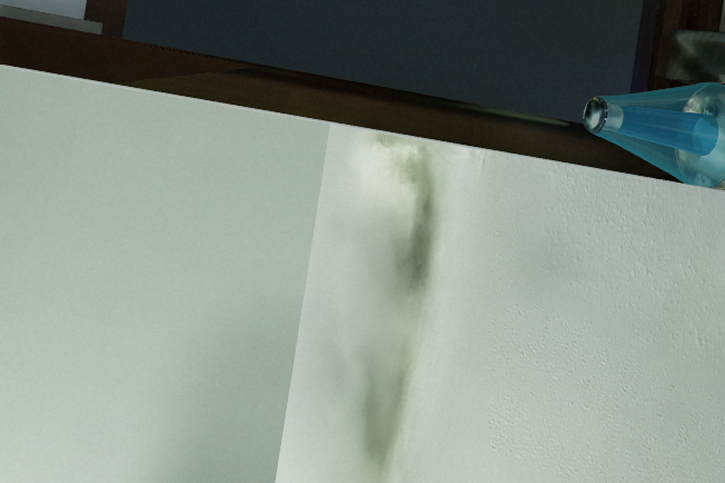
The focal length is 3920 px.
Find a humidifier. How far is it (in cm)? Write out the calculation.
Pixel: (713, 136)
Endpoints: (659, 89), (670, 174)
Apparent size = √((670 - 659)² + (174 - 89)²) = 86 px
Actual size ≈ 10.0 cm
Depth = focal length · actual size / apparent size = 3920 · 10.0 / 86 = 455.8 cm
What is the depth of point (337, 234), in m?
4.14
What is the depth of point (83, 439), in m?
3.98
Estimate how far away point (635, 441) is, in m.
4.39
